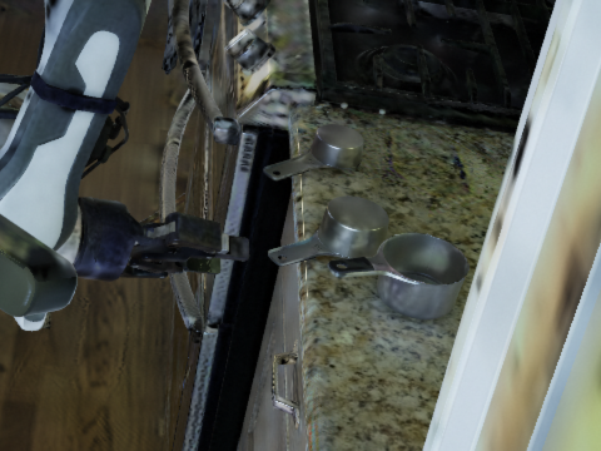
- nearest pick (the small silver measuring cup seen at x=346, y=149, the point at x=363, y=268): the point at x=363, y=268
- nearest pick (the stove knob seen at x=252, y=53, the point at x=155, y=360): the stove knob seen at x=252, y=53
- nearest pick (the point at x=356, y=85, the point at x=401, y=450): the point at x=401, y=450
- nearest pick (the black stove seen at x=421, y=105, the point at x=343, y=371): the point at x=343, y=371
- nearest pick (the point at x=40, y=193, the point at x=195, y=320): the point at x=40, y=193
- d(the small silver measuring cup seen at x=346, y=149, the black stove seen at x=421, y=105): 0.18 meters
